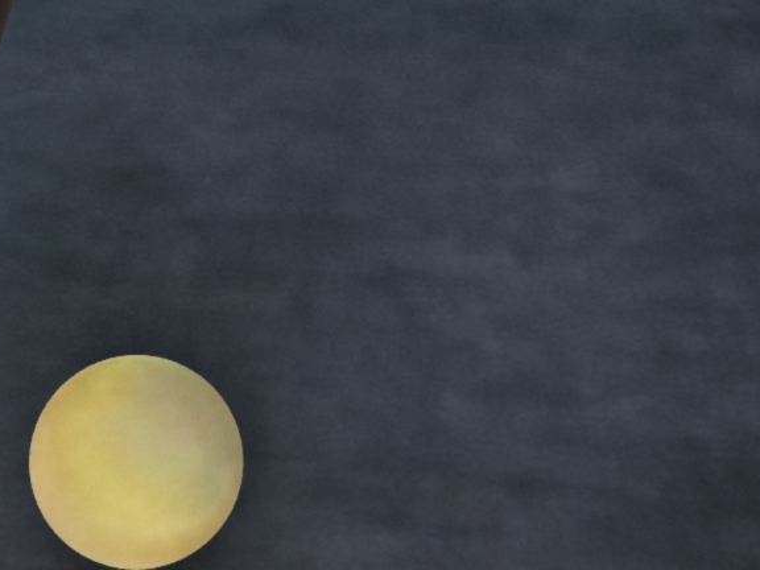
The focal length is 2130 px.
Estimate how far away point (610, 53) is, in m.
0.90
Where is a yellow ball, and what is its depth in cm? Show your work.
Location: (147, 470)
Edge pixels: (29, 462), (242, 462)
Size in the image = 242 - 29 = 213 px
Actual size ~ 6.3 cm
Depth = focal length * actual size / size in the image = 2130 * 6.3 / 213 = 63.0 cm
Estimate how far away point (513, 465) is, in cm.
69.2
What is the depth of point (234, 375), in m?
0.72
